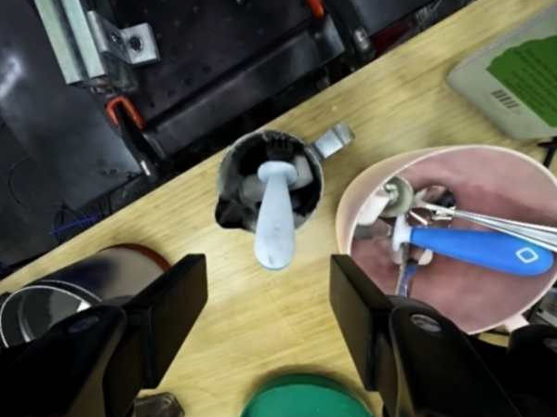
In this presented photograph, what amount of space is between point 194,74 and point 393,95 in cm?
21.1

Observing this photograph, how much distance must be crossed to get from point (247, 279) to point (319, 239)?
9.9 centimetres

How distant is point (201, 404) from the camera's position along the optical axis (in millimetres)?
301

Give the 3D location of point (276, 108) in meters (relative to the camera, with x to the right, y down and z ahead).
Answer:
(-0.005, -0.449, 0.888)

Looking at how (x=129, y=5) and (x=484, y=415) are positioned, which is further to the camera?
(x=129, y=5)

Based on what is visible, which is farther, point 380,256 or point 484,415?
point 380,256

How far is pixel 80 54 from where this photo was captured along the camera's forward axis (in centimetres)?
20.3

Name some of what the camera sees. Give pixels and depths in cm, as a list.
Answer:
- black wire rack (549, 158): 17.6 cm
- blue handled utensil (529, 255): 11.7 cm

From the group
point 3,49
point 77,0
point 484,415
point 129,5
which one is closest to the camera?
point 484,415

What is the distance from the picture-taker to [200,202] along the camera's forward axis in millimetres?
226

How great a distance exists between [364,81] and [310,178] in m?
0.102

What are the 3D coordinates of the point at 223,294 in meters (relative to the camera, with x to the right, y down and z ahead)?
(-0.067, 0.107, 0.251)

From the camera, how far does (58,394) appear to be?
0.026 meters

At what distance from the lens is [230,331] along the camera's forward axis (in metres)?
0.264

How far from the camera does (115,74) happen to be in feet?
0.686

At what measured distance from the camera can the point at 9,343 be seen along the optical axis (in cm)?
18.7

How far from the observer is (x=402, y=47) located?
6.74 inches

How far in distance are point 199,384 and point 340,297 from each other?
13.46 inches
